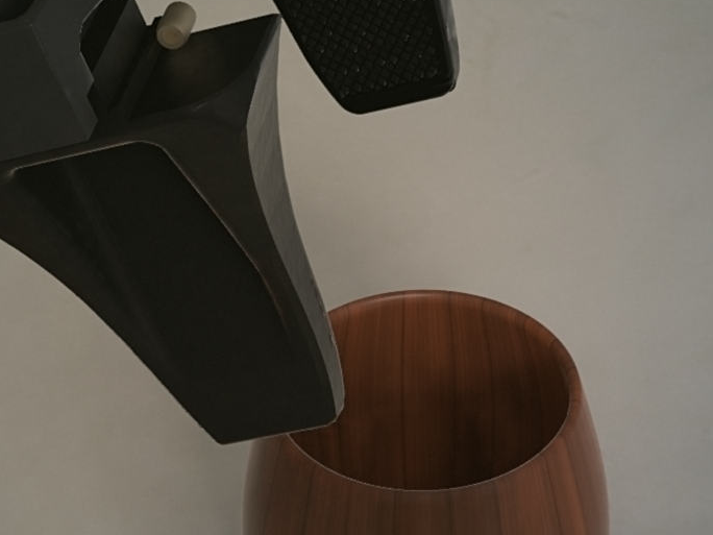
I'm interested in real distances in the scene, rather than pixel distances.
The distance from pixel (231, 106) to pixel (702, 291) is 40 cm.
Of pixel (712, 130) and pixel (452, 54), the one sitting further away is pixel (712, 130).
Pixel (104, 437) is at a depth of 86 cm.
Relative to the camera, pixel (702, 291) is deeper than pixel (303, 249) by 35 cm.
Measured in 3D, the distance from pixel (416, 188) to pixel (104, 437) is 12 cm.
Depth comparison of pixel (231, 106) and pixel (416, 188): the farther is pixel (416, 188).
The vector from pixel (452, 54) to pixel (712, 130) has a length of 32 cm.
